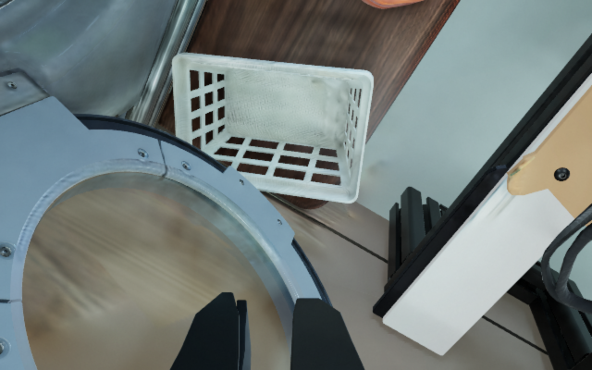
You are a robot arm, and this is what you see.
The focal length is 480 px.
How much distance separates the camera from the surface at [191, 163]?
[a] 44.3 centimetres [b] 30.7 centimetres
b
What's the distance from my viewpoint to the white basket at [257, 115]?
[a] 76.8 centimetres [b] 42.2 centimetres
b
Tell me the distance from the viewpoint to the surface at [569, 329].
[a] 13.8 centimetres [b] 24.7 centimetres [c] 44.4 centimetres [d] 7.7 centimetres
c
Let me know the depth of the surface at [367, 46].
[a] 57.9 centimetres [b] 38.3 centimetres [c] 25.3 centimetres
b
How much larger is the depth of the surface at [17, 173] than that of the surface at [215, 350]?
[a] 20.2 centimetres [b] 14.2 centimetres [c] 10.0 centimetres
c
